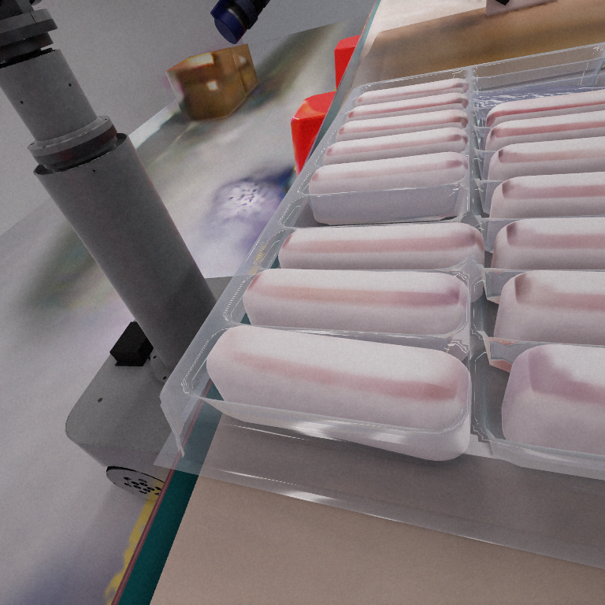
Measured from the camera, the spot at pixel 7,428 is 1372 mm away.
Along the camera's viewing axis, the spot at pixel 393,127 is 311 mm out.
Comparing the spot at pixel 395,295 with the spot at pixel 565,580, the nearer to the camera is the spot at pixel 565,580.
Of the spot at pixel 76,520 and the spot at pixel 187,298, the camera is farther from the spot at pixel 76,520.
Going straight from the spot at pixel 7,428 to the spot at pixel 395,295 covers 1674 mm.
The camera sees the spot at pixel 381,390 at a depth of 134 mm.
